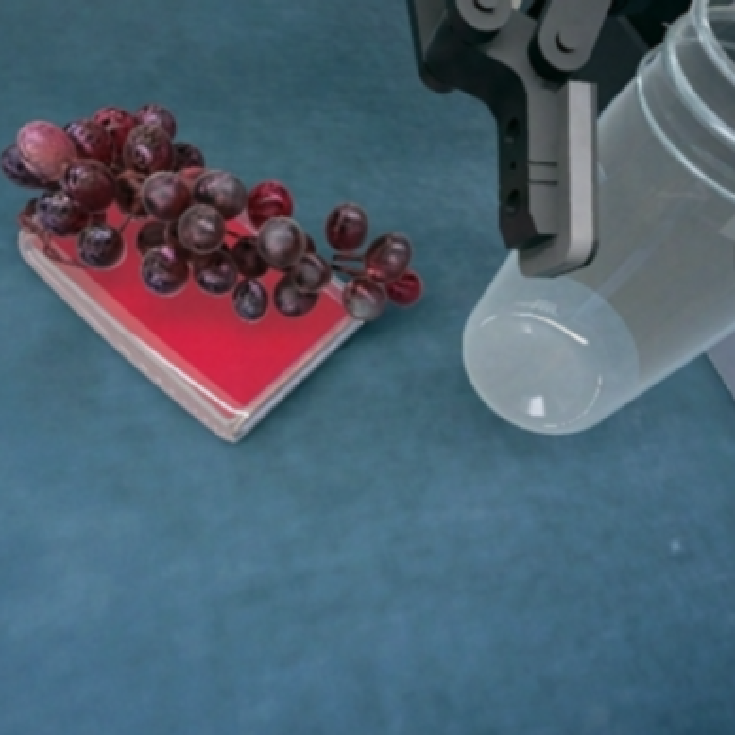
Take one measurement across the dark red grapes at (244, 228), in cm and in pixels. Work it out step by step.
Actual size ≈ 16.4 cm
Endpoints: (5, 148), (422, 288)
Size in the image = sqrt((422 - 5)^2 + (288 - 148)^2) = 440 px
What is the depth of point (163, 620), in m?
0.180
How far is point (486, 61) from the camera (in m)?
0.116
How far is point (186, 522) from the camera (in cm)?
19.6
